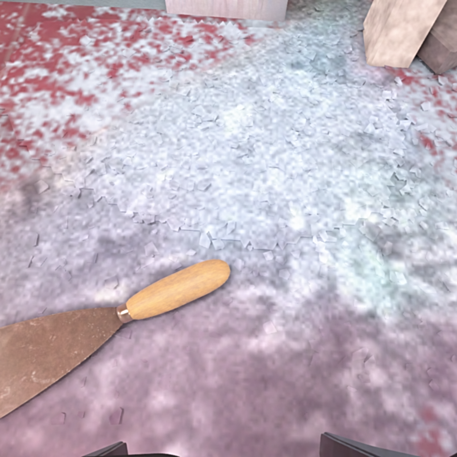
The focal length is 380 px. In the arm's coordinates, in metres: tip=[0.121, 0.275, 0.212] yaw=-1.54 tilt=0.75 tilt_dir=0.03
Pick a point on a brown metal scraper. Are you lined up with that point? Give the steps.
Brown metal scraper: pixel (33, 364)
Where the gripper would land if lowered vertically: (223, 414)
Offset right in the picture ≈ -0.158 m
Offset up in the picture ≈ 0.045 m
Picture right, in the arm's axes = (cos(yaw), sin(yaw)) = (cos(-1.54), sin(-1.54)) = (0.031, -1.000)
Picture up, in the arm's axes = (-sin(yaw), cos(yaw)) = (1.000, 0.031)
Move = offset right × picture right + offset up × picture up = -0.158 × (0.031, -1.000) + 0.045 × (1.000, 0.031) = (0.040, 0.159) m
Goal = tip + move = (0.121, 0.275) + (0.040, 0.159) = (0.161, 0.434) m
Distance to move = √(0.040² + 0.159²) = 0.164 m
Lined up (within 0.02 m)? 0.164 ≥ 0.02, so no
